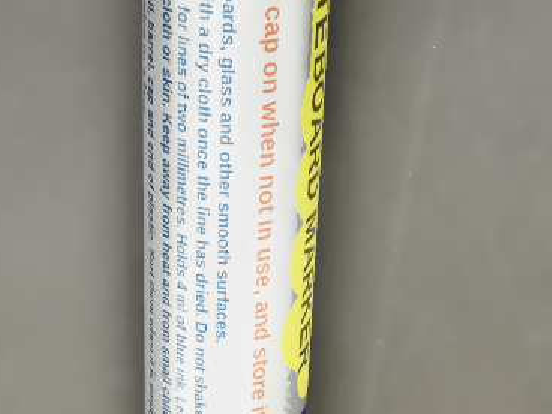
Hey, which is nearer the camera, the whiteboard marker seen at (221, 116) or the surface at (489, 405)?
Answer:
whiteboard marker seen at (221, 116)
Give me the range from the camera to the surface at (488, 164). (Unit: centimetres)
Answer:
16.6
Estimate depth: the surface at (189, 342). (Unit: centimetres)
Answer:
15.5
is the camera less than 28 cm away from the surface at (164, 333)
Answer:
Yep
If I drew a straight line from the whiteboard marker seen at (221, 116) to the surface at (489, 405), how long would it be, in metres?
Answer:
0.059
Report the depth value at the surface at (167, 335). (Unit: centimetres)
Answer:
15.6
